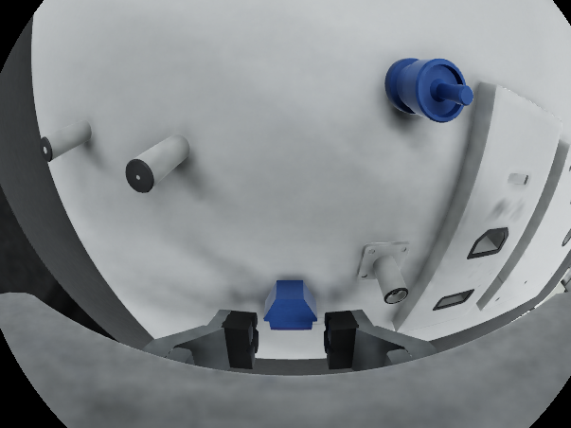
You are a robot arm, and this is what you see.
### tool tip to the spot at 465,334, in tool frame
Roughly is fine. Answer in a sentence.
It needs 17 cm right, 8 cm down and 7 cm forward.

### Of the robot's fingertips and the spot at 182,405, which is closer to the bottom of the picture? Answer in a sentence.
The spot at 182,405 is nearer the bottom of the picture than the robot's fingertips.

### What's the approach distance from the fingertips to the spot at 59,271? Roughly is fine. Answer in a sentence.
That'd be 2 cm.

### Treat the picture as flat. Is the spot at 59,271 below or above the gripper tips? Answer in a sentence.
The spot at 59,271 appears above the gripper tips in the picture.

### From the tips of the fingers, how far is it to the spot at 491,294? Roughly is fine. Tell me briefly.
Roughly 12 cm.

